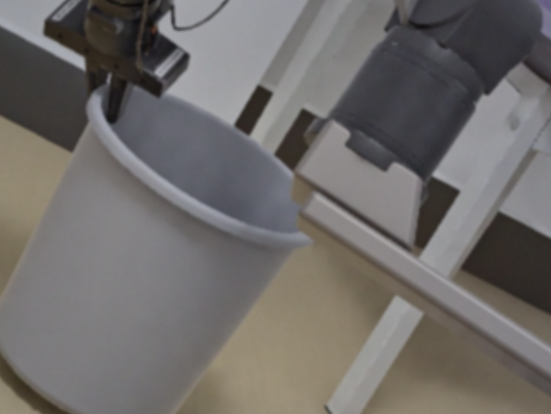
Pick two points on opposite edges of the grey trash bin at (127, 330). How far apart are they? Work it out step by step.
Physical size ≈ 19.6 cm
Opposite edges: (43, 213), (246, 315)
Size in the image = √((246 − 43)² + (315 − 213)²) = 227 px
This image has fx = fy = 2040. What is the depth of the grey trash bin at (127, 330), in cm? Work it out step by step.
Distance = focal length × physical size ÷ size in the image = 2040 × 19.6 ÷ 227 = 176.1 cm
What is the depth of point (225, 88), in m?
2.32
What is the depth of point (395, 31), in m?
1.34
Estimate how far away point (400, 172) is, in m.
1.31
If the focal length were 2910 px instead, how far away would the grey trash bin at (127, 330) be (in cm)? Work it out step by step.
Distance = focal length × physical size ÷ size in the image = 2910 × 19.6 ÷ 227 = 251.3 cm
